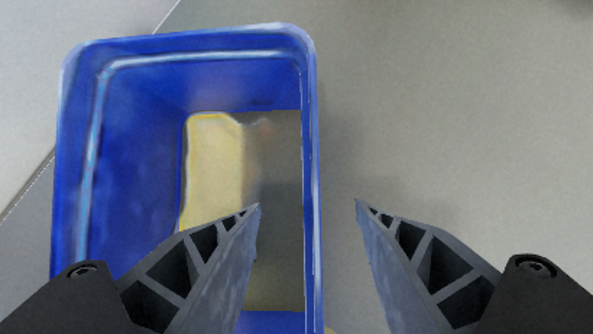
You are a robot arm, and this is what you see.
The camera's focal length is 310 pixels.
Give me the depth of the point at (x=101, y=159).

about 14.2 cm

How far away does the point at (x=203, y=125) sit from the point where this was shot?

about 20.8 cm

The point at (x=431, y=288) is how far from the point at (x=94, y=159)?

about 14.1 cm

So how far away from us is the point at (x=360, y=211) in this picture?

about 10.9 cm

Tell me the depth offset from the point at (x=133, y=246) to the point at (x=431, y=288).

about -8.1 cm

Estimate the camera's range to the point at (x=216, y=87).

about 16.4 cm

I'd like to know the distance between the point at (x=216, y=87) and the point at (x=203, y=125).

about 5.1 cm

